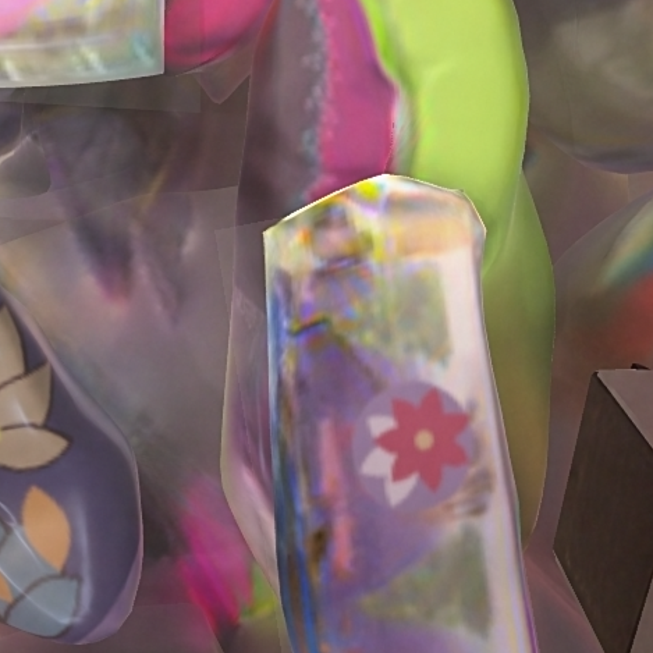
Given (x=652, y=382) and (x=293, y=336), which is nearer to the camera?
(x=652, y=382)

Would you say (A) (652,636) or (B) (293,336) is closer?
(A) (652,636)

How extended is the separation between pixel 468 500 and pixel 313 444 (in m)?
0.034

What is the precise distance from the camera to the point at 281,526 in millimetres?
170

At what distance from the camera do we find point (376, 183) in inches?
6.93

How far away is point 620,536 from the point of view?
0.086 meters

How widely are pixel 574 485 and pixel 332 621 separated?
0.276ft

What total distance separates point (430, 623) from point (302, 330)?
66 millimetres

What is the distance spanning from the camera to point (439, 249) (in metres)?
0.173

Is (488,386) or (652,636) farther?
(488,386)

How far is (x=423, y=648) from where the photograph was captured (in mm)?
168

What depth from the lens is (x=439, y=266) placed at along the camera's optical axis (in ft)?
0.566

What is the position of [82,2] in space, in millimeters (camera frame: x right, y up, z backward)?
(-50, 67, -163)

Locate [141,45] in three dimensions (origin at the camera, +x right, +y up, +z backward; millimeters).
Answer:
(-39, 59, -166)

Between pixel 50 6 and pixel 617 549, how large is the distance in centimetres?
14.6

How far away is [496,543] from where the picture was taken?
0.172 m

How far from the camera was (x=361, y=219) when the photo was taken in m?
0.173

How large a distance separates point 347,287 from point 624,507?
9.3cm

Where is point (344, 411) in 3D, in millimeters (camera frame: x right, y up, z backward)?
(4, -18, -168)

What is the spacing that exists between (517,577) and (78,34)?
14.6 cm

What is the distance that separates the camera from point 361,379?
169mm
